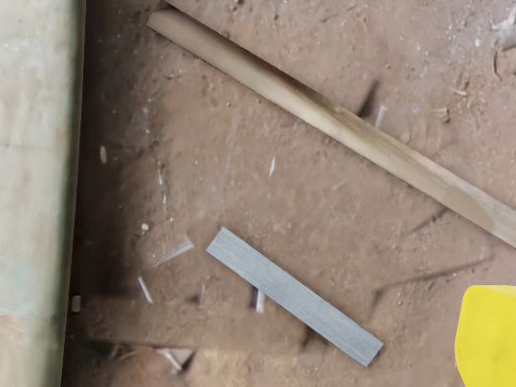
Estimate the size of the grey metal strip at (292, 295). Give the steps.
True span ≈ 15.3 cm
Edge pixels: (214, 238), (375, 355)
Span in the image = √((375 − 214)² + (355 − 238)²) = 199 px
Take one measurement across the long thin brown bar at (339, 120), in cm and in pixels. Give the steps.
True span ≈ 2.4 cm
Edge pixels: (330, 137), (346, 109)
Span in the image = √((346 − 330)² + (137 − 109)²) = 32 px
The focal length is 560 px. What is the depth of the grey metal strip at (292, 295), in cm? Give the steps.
Depth = focal length × true span ÷ span in the image = 560 × 15.3 ÷ 199 = 43.1 cm
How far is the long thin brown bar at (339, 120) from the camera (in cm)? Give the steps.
Depth = focal length × true span ÷ span in the image = 560 × 2.4 ÷ 32 = 42.0 cm
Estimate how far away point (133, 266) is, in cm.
44.3
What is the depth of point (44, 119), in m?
0.382
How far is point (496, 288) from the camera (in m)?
0.083
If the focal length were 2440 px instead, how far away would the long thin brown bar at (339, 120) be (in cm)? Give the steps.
Depth = focal length × true span ÷ span in the image = 2440 × 2.4 ÷ 32 = 183.0 cm
